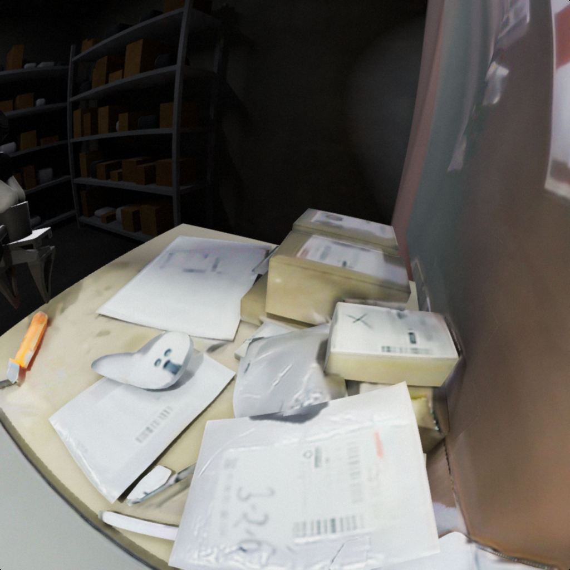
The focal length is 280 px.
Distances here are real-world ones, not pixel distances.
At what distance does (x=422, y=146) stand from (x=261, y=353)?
0.97 m

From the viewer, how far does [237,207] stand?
207.1 cm

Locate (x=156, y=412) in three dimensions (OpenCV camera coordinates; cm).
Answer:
(-12.4, 12.3, 22.8)

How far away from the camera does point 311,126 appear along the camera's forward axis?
1571 mm

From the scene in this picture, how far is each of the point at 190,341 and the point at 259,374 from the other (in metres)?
0.08

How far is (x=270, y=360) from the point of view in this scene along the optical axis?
0.28m

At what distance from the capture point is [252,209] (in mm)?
2025

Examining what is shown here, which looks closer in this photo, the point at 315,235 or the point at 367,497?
the point at 367,497

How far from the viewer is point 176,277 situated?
441 mm

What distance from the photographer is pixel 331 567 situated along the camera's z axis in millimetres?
95

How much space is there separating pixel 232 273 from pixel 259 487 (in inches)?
13.94

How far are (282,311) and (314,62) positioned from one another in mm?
1762

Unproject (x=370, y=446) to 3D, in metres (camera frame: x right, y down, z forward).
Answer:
(0.058, 0.110, 0.161)

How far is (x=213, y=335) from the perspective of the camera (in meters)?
0.35

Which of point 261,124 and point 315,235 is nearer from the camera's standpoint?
point 315,235

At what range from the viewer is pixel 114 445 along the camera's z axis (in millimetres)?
185

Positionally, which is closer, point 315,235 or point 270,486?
point 270,486
